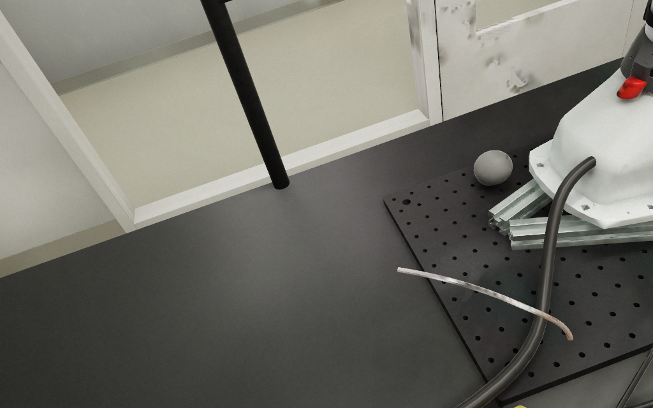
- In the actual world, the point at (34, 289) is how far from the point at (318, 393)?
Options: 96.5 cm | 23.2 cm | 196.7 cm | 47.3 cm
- 47.3 cm
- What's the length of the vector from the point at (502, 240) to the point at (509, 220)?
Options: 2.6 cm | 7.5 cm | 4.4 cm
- 2.6 cm
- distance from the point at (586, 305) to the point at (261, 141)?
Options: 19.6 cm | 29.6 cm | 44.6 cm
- 44.6 cm
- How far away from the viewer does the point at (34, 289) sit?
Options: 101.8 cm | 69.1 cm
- 69.1 cm
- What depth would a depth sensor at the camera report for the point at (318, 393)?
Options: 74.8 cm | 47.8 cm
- 47.8 cm
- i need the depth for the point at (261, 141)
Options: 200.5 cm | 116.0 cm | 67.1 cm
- 67.1 cm
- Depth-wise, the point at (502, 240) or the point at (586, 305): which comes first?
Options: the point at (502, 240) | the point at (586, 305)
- the point at (586, 305)
